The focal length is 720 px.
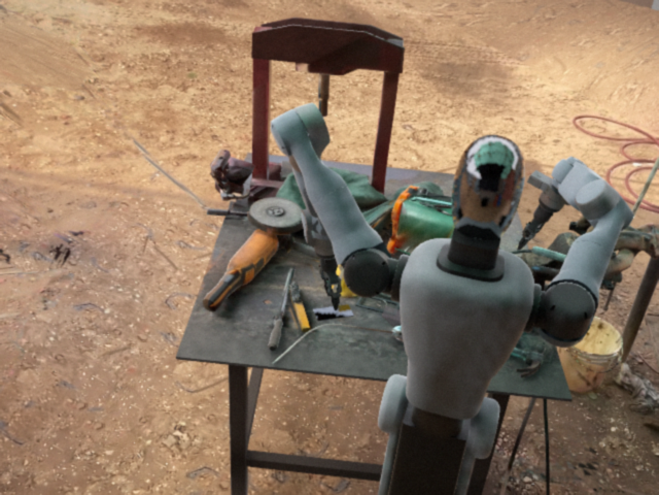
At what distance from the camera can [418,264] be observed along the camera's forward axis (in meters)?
1.468

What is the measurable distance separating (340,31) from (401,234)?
0.658 m

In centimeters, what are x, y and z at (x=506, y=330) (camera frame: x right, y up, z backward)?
(35.2, -16.5, -143.1)

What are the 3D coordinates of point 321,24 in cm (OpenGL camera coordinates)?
(-2.5, 71.0, -228.9)

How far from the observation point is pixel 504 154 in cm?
132.2

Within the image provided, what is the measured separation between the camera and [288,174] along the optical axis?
2.473 metres

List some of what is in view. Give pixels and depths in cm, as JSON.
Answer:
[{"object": "long screwdriver", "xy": [274, 333], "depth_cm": 196.3}, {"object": "rectangular glass plate", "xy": [344, 312], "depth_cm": 209.3}, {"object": "orange angle grinder", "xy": [267, 242], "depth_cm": 222.0}]

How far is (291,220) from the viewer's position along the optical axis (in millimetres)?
2274

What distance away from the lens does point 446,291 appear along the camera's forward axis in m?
1.416

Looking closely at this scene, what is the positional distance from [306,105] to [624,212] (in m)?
0.769

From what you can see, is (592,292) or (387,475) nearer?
(592,292)

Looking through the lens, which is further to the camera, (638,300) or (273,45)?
(638,300)

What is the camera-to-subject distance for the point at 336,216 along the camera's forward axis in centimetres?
153.6

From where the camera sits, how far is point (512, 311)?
1406mm

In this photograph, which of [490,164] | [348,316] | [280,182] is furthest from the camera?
[280,182]

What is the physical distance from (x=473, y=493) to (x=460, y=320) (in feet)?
3.542

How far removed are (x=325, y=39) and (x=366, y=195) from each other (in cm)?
54.4

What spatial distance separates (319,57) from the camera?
88.70 inches
